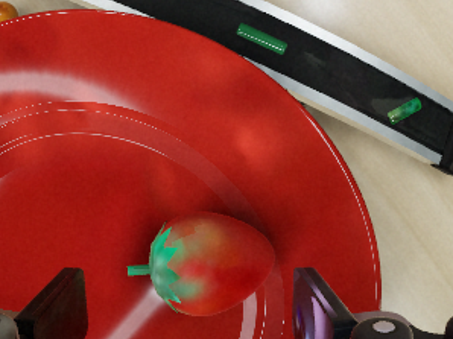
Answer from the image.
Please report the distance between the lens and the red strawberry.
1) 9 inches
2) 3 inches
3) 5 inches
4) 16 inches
3)
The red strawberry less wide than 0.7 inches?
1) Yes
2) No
2)
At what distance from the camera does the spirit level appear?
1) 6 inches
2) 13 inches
1)
